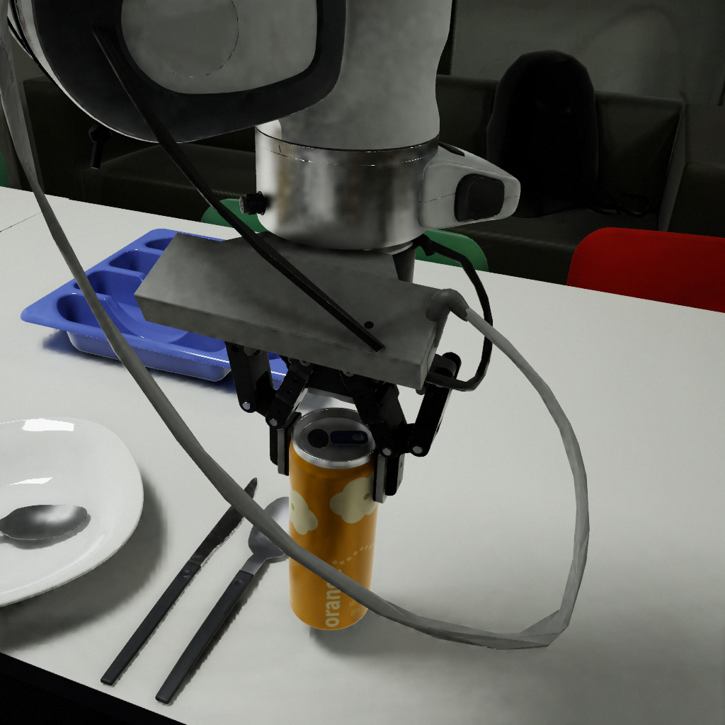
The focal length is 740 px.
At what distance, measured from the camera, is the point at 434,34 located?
1.019 feet

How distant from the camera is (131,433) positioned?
28.23 inches

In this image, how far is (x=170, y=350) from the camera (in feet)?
2.52

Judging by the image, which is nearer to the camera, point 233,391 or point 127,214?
point 233,391

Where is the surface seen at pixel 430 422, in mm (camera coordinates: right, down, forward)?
(38, 33, 409)

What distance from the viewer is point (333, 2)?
10.78 inches

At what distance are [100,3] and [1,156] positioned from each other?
4.377ft

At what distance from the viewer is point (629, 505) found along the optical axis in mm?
652

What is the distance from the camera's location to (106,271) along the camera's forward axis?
921 millimetres

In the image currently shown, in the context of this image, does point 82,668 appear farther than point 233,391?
No

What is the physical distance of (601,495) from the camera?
26.08 inches

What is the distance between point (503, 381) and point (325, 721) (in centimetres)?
43.7

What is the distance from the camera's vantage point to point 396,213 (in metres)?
0.34

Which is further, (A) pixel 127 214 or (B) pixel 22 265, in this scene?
(A) pixel 127 214

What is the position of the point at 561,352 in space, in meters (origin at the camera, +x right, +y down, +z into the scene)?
(0.233, -0.012, 0.872)

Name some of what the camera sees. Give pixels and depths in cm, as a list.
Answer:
- black handled knife (153, 621): 53.0 cm
- spoon (257, 540): 60.0 cm

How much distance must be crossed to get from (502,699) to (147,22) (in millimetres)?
445

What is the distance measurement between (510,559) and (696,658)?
146 mm
